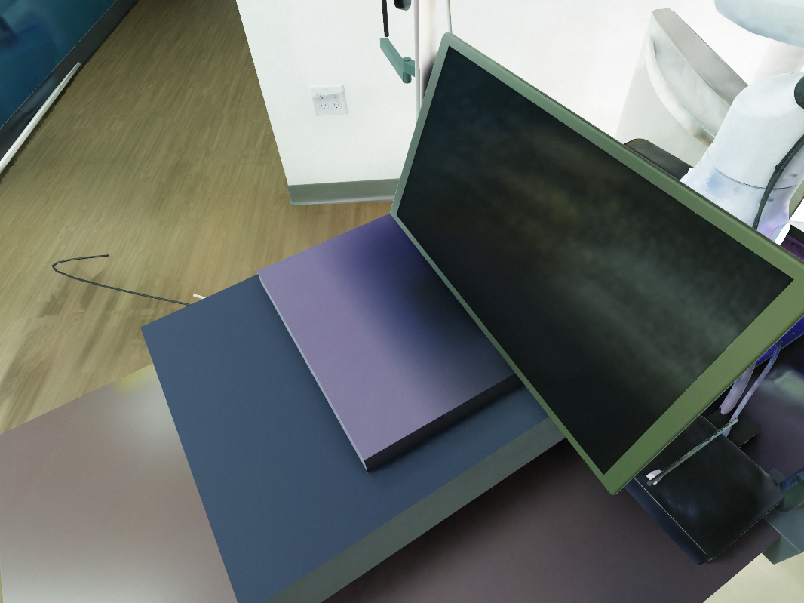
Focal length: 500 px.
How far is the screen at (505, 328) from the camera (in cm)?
43.9
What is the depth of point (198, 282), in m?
1.90
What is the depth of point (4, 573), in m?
0.57
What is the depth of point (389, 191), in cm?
209.7
